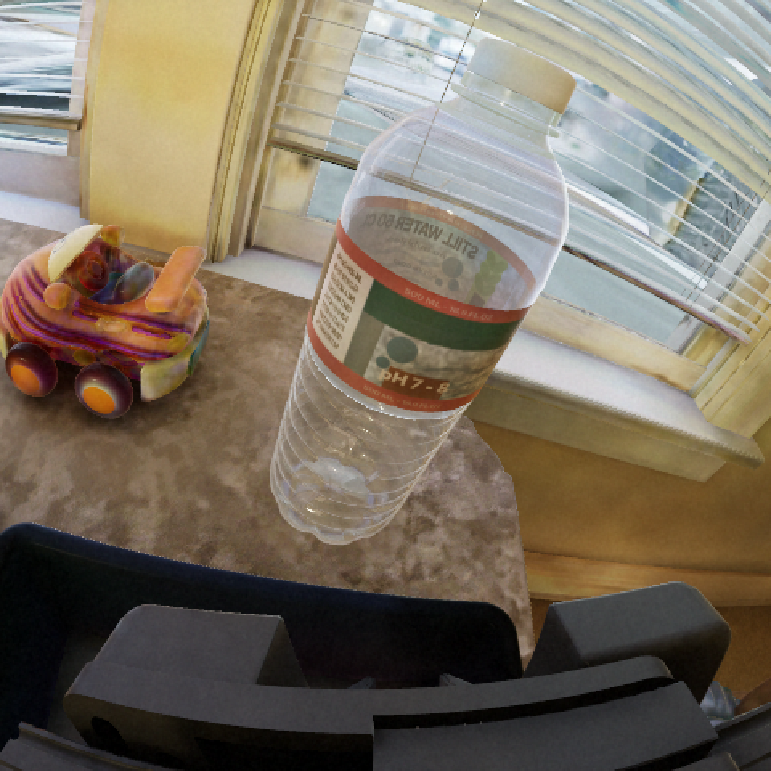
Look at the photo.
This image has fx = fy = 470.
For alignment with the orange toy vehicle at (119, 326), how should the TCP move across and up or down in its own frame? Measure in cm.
left: 12.5 centimetres and up: 11.0 centimetres
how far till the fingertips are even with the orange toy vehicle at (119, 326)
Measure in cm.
7.9 centimetres
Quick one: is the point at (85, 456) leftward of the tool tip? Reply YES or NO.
YES
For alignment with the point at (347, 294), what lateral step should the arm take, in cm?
left: 1.7 centimetres
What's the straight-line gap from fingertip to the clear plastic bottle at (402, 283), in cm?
12.6 centimetres
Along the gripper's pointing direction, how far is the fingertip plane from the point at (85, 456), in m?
0.064 metres
